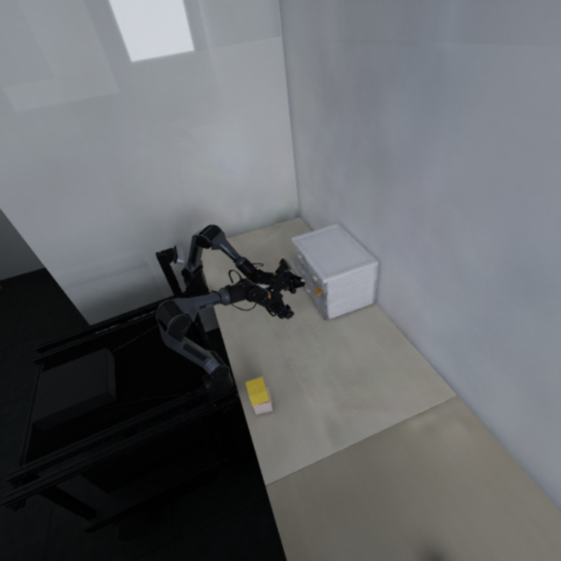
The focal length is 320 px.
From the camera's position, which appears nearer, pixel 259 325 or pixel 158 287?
pixel 259 325

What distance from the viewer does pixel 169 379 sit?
1.29 m

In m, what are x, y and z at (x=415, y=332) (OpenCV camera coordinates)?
(0.509, 0.197, 1.218)

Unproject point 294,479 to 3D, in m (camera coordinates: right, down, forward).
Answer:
(0.040, 0.592, 0.956)

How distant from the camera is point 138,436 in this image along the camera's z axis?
1.10 m

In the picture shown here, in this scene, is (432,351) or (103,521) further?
(103,521)

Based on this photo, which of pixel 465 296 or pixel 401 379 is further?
pixel 401 379

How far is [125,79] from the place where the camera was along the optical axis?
55.62 inches

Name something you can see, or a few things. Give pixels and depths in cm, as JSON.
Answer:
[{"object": "yellow cube", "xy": [254, 389], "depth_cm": 106.5}, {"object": "white drawer box", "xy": [349, 287], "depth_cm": 133.8}]

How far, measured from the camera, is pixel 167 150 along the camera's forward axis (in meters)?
1.64

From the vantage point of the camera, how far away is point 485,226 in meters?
0.77

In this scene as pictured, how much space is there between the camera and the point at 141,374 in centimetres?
132.2

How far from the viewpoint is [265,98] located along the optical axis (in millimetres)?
1638

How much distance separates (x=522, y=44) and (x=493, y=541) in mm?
1093

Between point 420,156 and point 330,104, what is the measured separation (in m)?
0.55

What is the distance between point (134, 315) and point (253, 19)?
4.817 ft

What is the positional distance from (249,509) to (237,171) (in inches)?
68.59

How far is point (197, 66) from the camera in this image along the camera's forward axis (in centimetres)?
146.8
